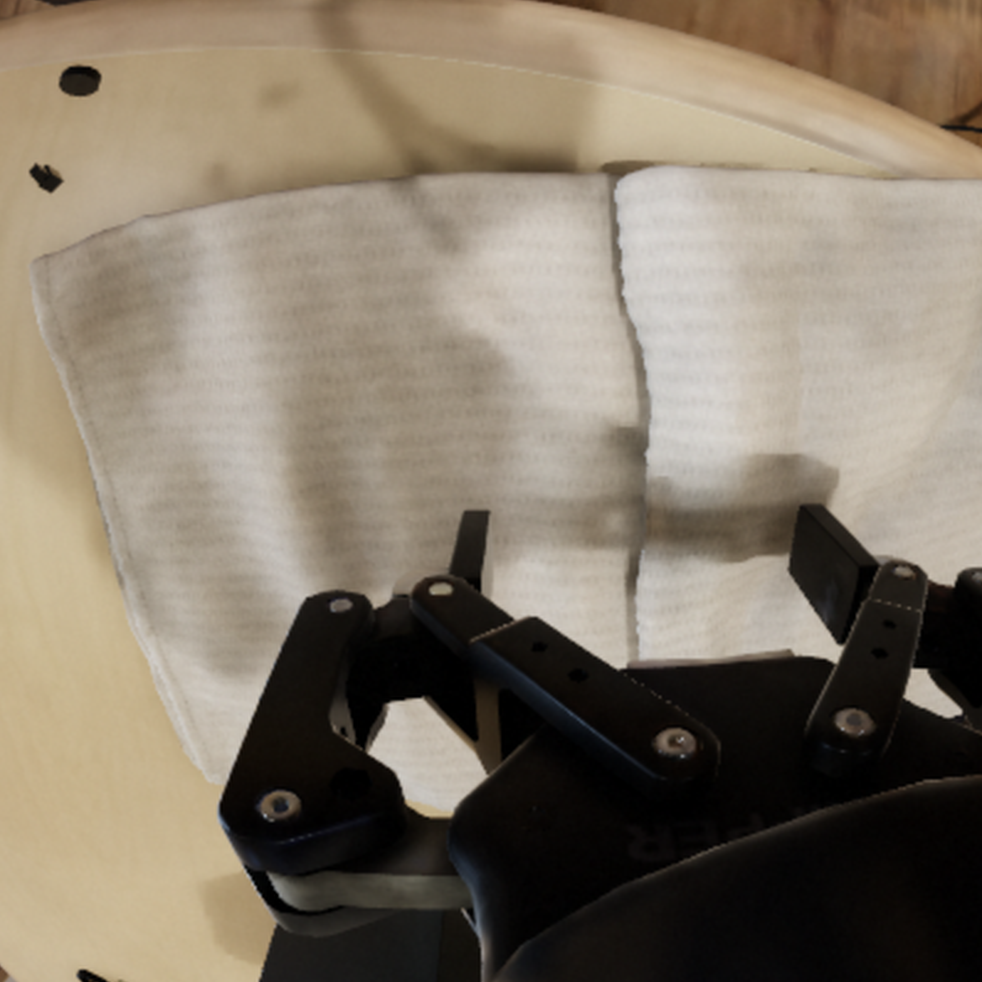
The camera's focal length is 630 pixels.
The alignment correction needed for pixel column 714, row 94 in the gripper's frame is one inch right and five inches up.
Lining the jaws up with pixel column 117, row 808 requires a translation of ten inches left and seven inches down.
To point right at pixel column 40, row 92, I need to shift seven inches left and six inches up.
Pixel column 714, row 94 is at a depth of six inches.
